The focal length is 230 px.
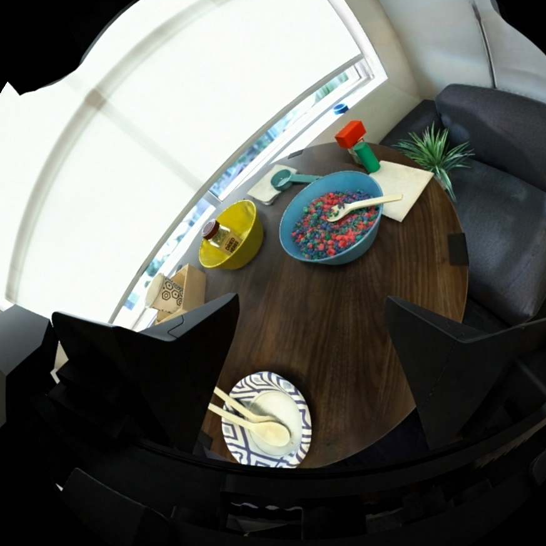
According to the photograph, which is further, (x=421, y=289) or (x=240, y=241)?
(x=240, y=241)

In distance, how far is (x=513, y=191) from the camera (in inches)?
25.06

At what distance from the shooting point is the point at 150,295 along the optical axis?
50.8 centimetres

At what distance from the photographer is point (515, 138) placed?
0.48 m

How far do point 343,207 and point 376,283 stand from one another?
134 mm

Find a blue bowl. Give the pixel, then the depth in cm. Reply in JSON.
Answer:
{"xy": [310, 194], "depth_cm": 39.4}

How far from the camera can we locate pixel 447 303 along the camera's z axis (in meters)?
0.23

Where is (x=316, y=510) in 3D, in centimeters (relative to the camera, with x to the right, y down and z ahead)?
(0.6, 4.2, 2.5)

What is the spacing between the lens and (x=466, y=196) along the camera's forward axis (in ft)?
2.67

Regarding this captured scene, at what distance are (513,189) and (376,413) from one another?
1.28 metres

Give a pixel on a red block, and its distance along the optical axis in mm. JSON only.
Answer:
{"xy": [350, 131], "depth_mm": 358}

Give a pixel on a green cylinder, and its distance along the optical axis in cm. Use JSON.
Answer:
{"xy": [363, 155], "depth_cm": 36.6}

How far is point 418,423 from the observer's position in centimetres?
84.0

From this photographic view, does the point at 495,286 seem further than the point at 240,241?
Yes

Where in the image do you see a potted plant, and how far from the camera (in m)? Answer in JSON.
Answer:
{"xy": [444, 182], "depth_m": 0.763}

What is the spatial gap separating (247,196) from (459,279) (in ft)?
1.93

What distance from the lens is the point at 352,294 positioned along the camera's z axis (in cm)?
31.8

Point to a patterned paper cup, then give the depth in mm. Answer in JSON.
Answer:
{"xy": [170, 291], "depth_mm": 478}

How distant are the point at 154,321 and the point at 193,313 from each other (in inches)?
53.27

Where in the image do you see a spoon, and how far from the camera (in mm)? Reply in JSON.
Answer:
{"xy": [381, 201], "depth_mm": 268}

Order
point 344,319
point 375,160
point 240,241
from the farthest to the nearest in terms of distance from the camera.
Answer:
1. point 240,241
2. point 375,160
3. point 344,319

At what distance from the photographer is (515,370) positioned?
3.0 cm

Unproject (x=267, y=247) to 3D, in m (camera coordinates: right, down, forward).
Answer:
(-0.012, -0.053, 0.487)
